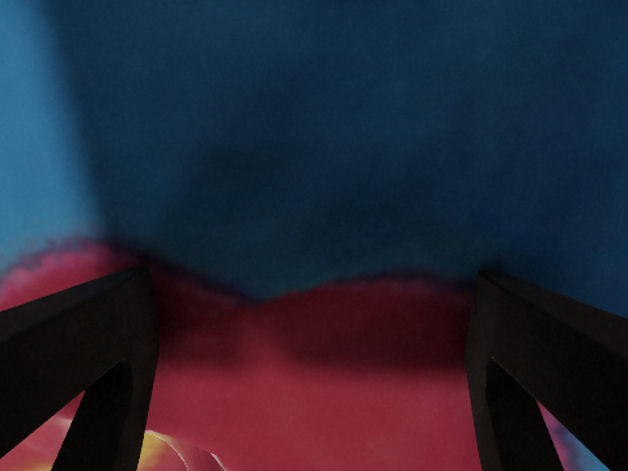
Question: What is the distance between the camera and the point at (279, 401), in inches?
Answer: 4.4 in

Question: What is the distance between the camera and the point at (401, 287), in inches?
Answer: 3.8 in

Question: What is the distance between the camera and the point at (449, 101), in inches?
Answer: 3.1 in

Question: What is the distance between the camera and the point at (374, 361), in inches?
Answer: 4.2 in

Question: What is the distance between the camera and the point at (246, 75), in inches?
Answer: 3.2 in

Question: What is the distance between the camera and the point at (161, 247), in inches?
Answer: 3.9 in

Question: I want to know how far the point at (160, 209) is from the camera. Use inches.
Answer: 3.7 in

